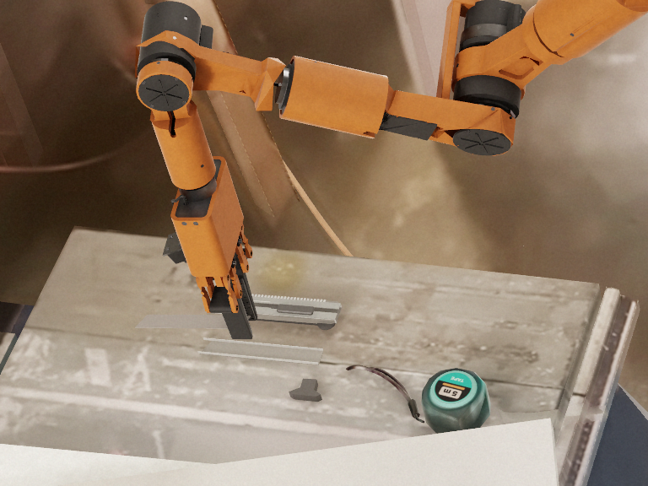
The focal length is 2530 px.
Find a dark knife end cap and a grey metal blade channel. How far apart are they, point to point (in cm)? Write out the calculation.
Dark knife end cap: pixel (305, 394), depth ≈ 259.1 cm
Grey metal blade channel: pixel (282, 355), depth ≈ 264.4 cm
Offset in the image plane ≈ 4.5 cm
Depth offset = 264.4 - 259.1 = 5.3 cm
Total distance = sqrt(offset in the image plane^2 + depth offset^2) = sqrt(4.5^2 + 5.3^2) = 7.0 cm
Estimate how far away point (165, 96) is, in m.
2.303
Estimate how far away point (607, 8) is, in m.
2.184
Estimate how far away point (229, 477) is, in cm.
247.8
